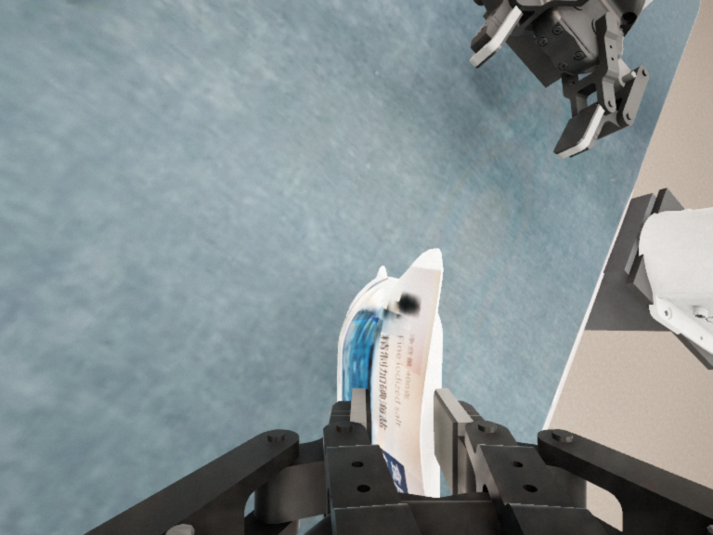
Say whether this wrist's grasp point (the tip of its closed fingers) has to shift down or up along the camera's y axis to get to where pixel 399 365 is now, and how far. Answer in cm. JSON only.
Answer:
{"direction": "up", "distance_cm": 2.5}

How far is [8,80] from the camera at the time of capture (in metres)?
0.272

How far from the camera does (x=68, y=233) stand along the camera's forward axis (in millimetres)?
275

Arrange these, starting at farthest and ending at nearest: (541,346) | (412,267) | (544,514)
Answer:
(541,346)
(412,267)
(544,514)

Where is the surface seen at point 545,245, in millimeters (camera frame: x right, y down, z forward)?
(219, -25, 464)

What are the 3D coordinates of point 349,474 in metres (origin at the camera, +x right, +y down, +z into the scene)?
(-0.001, 0.041, 0.079)

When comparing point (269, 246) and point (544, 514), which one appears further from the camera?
point (269, 246)

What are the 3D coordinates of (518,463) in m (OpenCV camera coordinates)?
(0.034, 0.041, 0.084)

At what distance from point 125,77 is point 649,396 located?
2.051 meters

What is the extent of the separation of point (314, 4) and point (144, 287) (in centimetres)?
29.9

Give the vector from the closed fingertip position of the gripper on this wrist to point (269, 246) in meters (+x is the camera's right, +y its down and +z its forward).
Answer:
(-0.088, -0.074, 0.181)

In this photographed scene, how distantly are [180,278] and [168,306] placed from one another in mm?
23

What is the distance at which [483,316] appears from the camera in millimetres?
414

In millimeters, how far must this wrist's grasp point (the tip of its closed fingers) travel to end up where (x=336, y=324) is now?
199

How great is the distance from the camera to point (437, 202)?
16.08 inches

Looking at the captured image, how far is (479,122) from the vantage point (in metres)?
0.447

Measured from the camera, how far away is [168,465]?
28.2cm

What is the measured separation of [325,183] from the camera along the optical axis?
1.179 feet

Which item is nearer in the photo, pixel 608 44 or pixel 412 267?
pixel 412 267

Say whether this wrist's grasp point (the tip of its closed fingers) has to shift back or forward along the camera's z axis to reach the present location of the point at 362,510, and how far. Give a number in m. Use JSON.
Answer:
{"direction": "back", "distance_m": 0.087}

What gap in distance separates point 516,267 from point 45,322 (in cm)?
42.2

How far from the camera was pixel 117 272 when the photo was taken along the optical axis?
0.932 feet

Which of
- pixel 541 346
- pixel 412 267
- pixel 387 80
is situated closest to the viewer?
pixel 412 267

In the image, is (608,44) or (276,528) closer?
(276,528)

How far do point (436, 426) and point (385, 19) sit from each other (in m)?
0.411

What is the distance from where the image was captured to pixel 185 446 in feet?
0.944

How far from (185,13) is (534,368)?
0.470 meters
